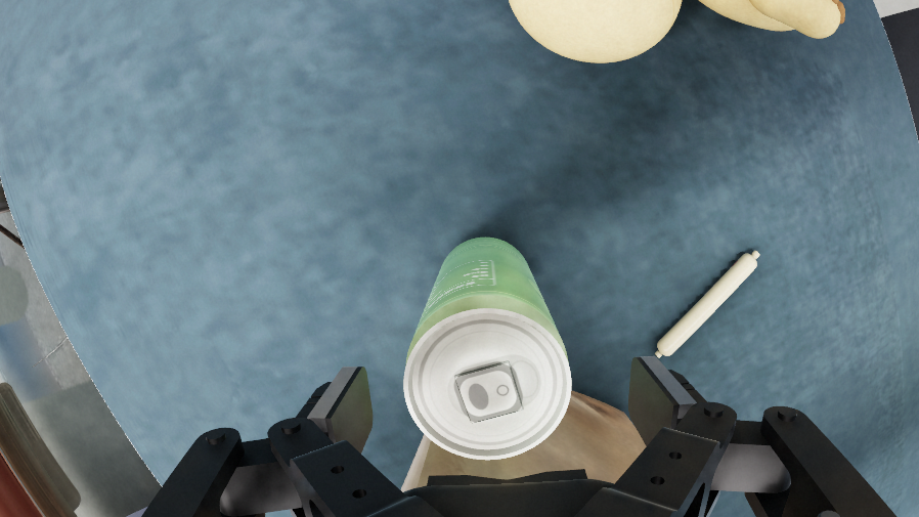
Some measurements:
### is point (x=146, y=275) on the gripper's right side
No.

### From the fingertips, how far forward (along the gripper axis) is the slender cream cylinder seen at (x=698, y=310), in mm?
Approximately 127 mm.

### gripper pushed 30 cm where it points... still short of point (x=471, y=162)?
No.

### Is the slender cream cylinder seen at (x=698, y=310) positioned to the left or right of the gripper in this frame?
Right.

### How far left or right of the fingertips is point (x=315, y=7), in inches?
4.3 in to the left.

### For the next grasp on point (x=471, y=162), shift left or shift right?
Left.

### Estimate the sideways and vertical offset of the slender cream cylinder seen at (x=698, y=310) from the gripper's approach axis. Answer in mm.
130 mm to the right and 13 mm down.

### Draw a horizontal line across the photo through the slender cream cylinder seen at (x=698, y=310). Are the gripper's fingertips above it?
No.

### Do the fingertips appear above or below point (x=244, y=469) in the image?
Above.

